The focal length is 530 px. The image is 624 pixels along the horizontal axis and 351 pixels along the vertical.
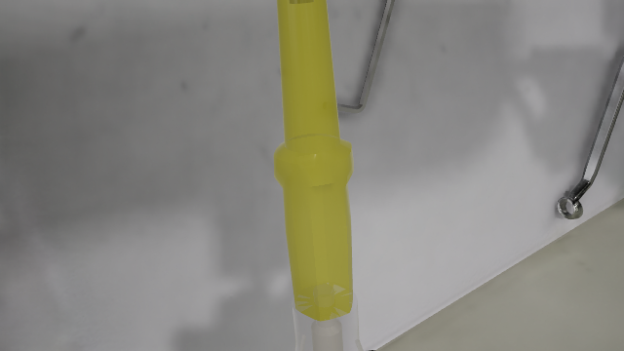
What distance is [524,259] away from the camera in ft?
1.607

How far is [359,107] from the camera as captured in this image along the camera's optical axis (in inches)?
12.94

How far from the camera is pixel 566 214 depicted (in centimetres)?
47.7

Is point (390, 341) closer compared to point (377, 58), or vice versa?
point (377, 58)

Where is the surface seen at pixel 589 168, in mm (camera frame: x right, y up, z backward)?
(249, 7, -473)

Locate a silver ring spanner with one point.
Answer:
(589, 177)

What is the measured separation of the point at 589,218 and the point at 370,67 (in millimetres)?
331

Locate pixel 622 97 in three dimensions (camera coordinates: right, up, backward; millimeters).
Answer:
(265, 67, -449)

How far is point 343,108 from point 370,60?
0.034m

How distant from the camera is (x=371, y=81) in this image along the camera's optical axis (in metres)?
0.326

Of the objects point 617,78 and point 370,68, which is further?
point 617,78

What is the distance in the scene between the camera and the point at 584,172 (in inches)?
18.73

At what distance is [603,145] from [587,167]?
0.076 feet

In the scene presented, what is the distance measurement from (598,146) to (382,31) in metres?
0.265

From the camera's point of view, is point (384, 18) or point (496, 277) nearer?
point (384, 18)

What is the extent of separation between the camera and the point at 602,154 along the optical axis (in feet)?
1.525

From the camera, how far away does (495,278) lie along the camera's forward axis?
1.566 ft

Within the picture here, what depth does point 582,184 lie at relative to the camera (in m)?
0.474
